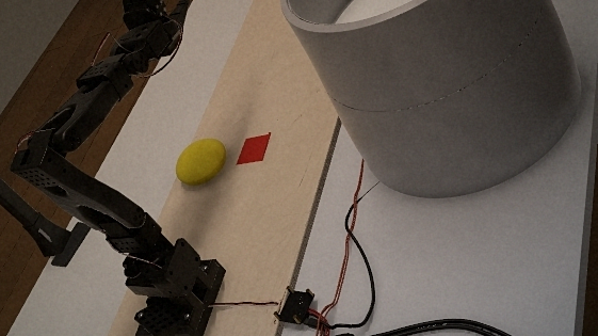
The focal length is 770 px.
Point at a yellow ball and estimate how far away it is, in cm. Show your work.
Position in the image: (189, 166)
Edges: (175, 174), (225, 149)
Span in pixels = sqrt((225 - 175)**2 + (174 - 149)**2) = 56 px
True span ~ 7.6 cm
Distance = focal length * true span / span in pixels = 770 * 7.6 / 56 = 104.5 cm
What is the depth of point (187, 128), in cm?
119.1
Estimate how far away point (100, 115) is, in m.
0.79
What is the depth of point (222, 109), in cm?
115.2
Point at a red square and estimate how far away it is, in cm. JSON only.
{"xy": [256, 152], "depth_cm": 103.6}
